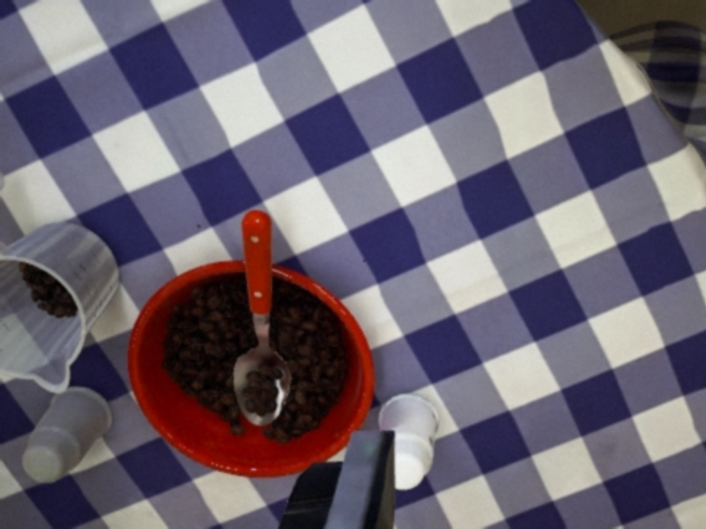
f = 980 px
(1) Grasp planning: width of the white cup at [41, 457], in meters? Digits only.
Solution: 0.041
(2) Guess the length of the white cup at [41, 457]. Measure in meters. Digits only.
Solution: 0.077
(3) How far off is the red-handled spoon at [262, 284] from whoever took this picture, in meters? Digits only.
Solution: 0.614
